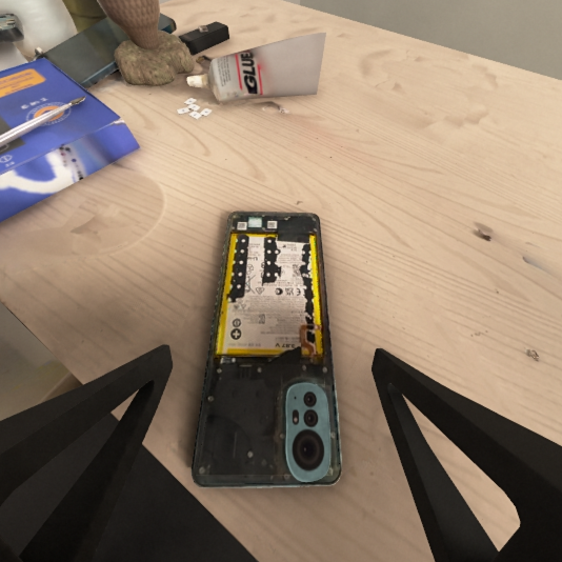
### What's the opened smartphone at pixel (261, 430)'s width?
~7.4 cm

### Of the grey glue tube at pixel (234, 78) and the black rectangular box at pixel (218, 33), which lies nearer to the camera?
the grey glue tube

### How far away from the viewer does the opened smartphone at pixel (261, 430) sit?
~10.8 cm

